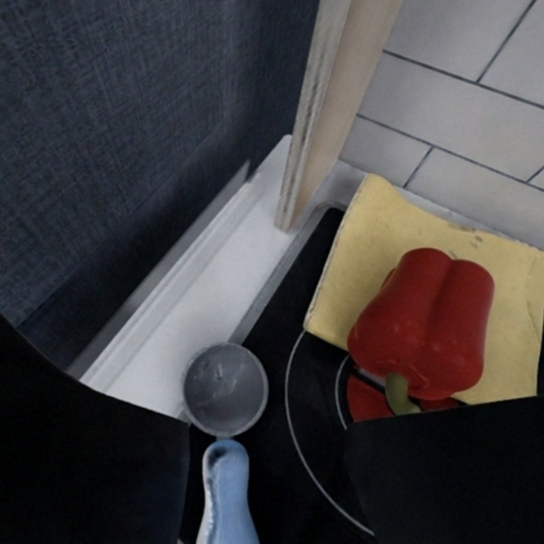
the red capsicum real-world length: 6.5 cm
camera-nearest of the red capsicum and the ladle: the red capsicum
